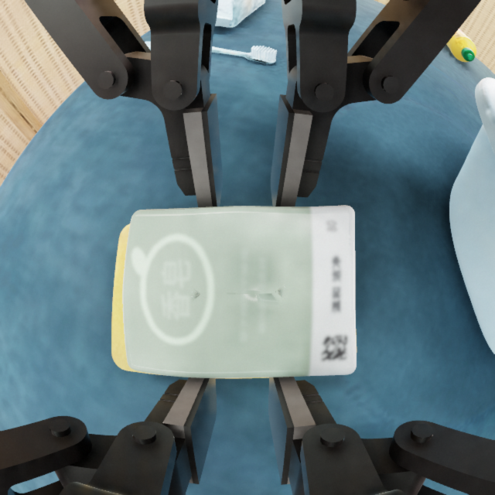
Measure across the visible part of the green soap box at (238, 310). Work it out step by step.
True size ≈ 5.0 cm
Edges: (238, 205), (239, 377)
Size in pixels = √((239 - 238)² + (377 - 205)²) = 172 px
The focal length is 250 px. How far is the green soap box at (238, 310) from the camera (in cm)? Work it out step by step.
Distance = focal length · true size / size in pixels = 250 · 5.0 / 172 = 7.3 cm
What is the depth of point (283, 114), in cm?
6.6
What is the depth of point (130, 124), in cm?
16.5
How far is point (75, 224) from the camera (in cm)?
13.8
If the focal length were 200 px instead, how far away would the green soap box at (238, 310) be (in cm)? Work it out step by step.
Distance = focal length · true size / size in pixels = 200 · 5.0 / 172 = 5.8 cm
